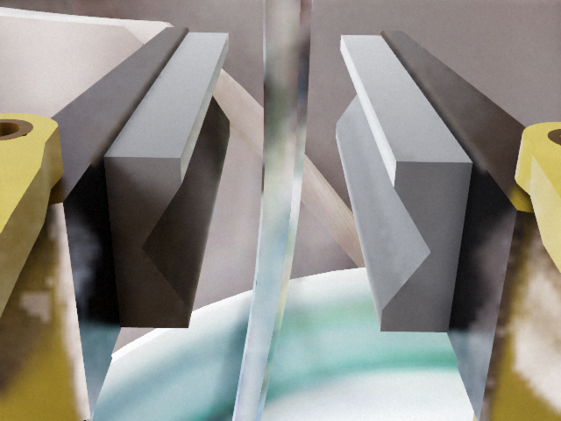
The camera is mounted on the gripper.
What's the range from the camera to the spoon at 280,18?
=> ~130 mm
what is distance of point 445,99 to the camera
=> ~84 mm
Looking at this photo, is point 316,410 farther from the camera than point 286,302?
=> yes
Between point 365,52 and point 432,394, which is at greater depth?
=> point 432,394
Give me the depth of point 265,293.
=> ~145 mm
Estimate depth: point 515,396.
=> ~61 mm
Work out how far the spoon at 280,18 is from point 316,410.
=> ~100 mm
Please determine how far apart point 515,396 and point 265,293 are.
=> ~88 mm
